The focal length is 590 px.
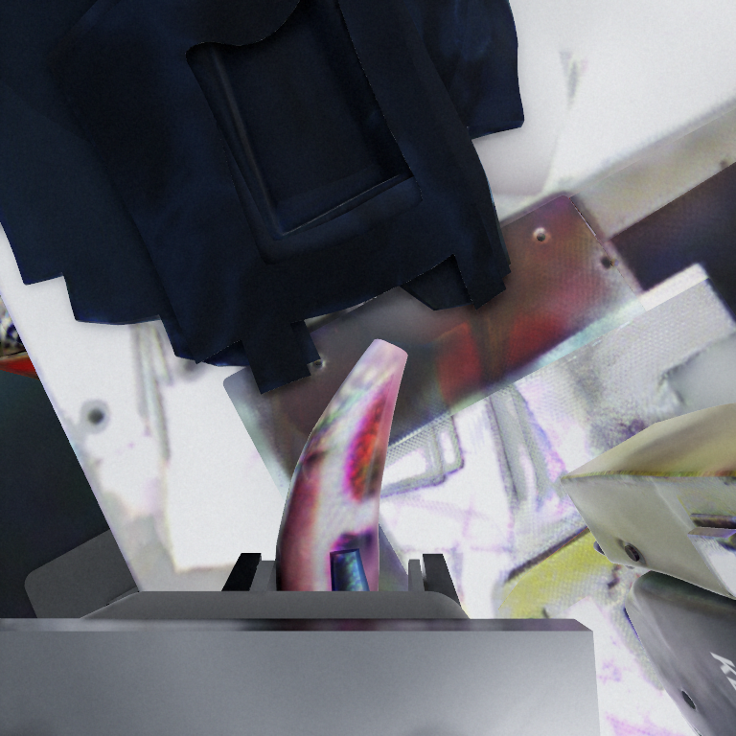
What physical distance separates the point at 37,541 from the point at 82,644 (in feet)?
5.253

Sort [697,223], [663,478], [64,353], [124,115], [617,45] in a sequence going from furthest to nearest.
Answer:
[617,45]
[697,223]
[64,353]
[124,115]
[663,478]

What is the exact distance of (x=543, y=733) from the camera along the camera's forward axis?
2.1 cm

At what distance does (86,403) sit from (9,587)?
46.53 inches

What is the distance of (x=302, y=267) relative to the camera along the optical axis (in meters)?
0.430

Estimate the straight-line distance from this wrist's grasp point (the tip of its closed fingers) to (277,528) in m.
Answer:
0.339

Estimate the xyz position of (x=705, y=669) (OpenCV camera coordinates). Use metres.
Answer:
(0.140, 0.125, 0.243)

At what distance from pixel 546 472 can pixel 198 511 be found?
0.266 m

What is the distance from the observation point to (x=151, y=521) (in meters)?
0.440

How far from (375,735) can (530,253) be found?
0.499m

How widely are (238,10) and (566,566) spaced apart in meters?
0.468

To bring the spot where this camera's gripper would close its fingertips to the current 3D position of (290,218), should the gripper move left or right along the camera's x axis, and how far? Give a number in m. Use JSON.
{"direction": "left", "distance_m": 0.054}

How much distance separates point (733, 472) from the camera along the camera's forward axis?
6.60 inches

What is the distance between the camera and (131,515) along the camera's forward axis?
441mm

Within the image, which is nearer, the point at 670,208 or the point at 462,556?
the point at 462,556

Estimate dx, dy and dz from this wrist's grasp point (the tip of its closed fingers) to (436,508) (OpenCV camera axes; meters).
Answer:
(0.057, 0.061, 0.324)

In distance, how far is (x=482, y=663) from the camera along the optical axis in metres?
0.021

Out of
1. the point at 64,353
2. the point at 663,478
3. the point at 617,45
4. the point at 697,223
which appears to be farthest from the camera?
the point at 617,45

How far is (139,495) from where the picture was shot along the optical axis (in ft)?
1.456

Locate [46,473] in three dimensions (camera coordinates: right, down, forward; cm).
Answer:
(-77.1, 25.4, 140.3)

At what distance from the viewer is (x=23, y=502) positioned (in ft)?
4.556

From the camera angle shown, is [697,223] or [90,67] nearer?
[90,67]

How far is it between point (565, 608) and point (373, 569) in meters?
0.372

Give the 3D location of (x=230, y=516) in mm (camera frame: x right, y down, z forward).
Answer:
(-104, 112, 442)

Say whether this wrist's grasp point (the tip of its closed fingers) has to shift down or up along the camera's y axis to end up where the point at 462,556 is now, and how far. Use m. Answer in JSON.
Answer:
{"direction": "down", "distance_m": 0.095}

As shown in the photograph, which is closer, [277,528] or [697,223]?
[277,528]

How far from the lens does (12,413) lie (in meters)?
1.431
